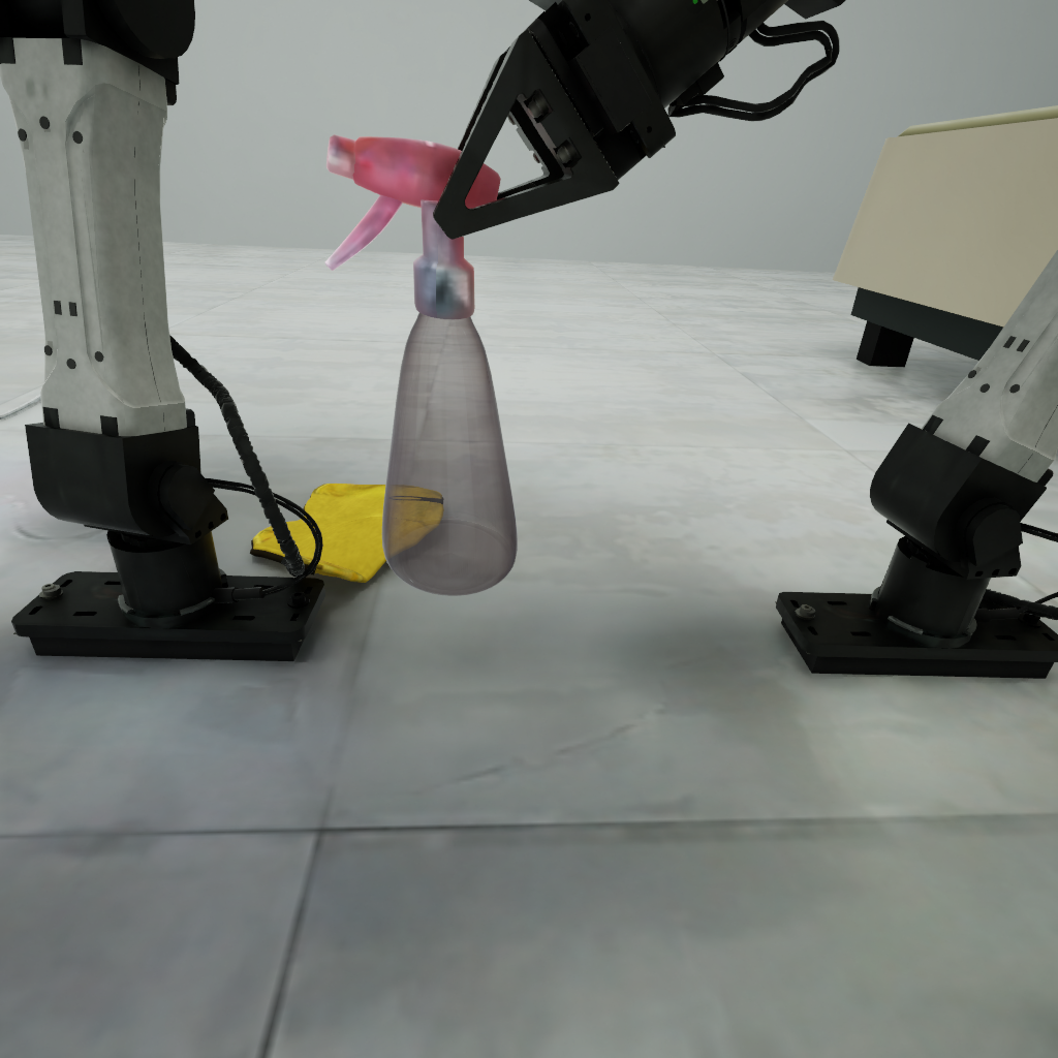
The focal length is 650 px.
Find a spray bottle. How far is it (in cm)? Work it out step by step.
Position in the image: (432, 496)
Edge pixels: (449, 319), (449, 596)
Apparent size = 596 - 319 = 277 px
Physical size ~ 15.9 cm
Distance = focal length * physical size / apparent size = 650 * 15.9 / 277 = 37.3 cm
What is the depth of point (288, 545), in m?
0.423
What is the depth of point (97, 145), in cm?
33.1
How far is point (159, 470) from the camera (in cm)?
38.8
